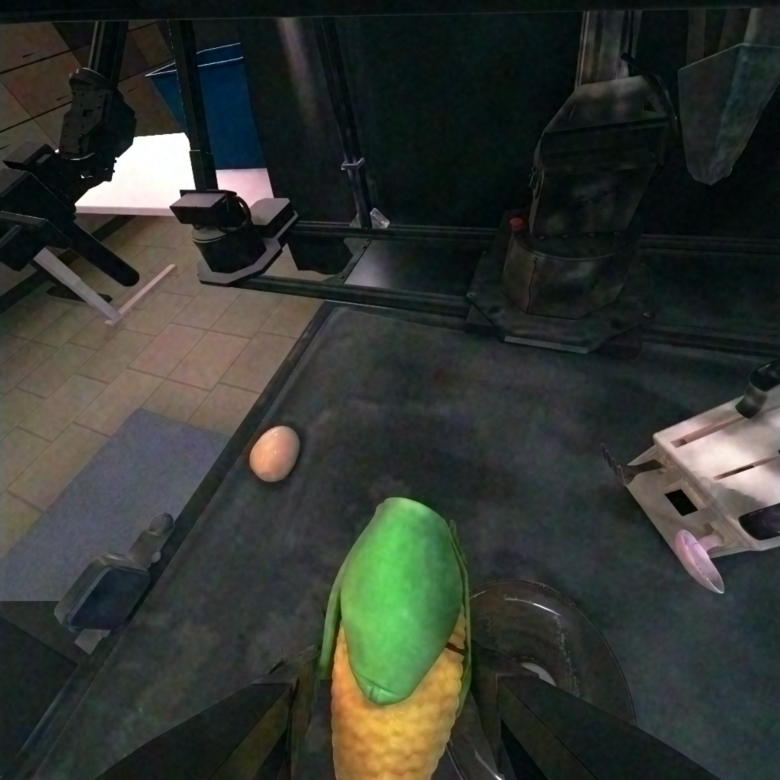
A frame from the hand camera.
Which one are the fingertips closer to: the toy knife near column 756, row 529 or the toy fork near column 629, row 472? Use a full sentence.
Between the toy knife near column 756, row 529 and the toy fork near column 629, row 472, the closer to the fingers is the toy knife.

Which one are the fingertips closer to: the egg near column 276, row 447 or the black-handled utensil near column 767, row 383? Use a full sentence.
Between the egg near column 276, row 447 and the black-handled utensil near column 767, row 383, the closer to the fingers is the black-handled utensil.

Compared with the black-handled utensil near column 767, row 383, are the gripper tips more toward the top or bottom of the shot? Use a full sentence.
The gripper tips are nearer the bottom of the shot than the black-handled utensil near column 767, row 383.

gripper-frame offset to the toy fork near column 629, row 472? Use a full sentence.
The gripper should go 169 mm right, 40 mm up and 106 mm forward.

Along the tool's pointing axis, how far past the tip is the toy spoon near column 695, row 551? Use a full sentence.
The forward offset of the toy spoon near column 695, row 551 from the gripper's fingertips along the gripper's pointing direction is 81 mm.

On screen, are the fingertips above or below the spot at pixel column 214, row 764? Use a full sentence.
The fingertips appear above the spot at pixel column 214, row 764 in the photo.

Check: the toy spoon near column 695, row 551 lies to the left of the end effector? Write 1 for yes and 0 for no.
0

